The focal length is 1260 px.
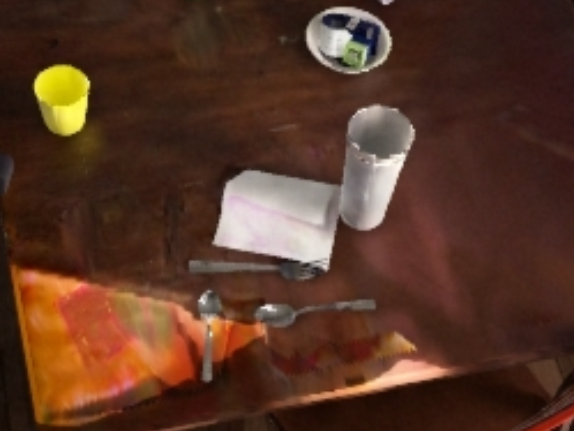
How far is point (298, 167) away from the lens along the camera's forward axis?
75.15 inches

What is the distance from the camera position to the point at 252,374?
5.615ft

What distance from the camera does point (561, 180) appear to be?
1.94 metres

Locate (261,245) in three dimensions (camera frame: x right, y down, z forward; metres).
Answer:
(-0.036, 0.043, 1.822)

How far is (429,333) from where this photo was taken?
1768 millimetres

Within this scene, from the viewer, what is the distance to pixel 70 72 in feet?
6.16

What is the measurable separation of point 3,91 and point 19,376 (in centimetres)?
76.0

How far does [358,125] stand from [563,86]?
47.1cm

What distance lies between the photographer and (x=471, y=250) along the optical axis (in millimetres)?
1851

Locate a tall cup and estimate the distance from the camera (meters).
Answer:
[369,178], 1.732 meters

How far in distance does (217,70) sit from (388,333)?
524 millimetres

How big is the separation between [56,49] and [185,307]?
1.650 ft

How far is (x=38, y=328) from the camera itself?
67.90 inches

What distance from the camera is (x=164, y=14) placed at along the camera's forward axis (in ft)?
6.74

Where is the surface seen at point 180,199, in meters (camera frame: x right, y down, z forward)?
(-0.155, -0.024, 1.859)

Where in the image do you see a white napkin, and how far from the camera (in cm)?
(266, 199), 186.6 cm
